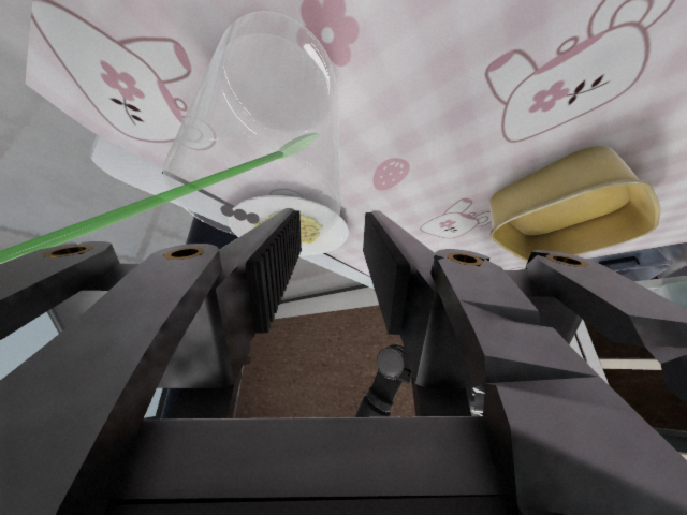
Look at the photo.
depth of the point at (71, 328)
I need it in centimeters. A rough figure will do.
~2 centimeters.
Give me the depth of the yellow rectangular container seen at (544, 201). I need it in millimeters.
~209 millimeters.
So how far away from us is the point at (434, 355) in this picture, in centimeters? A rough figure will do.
~4 centimeters.
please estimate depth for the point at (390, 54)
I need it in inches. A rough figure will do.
~5 inches.
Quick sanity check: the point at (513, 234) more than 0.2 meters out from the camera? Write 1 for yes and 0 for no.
1
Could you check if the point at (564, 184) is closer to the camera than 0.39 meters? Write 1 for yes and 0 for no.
1
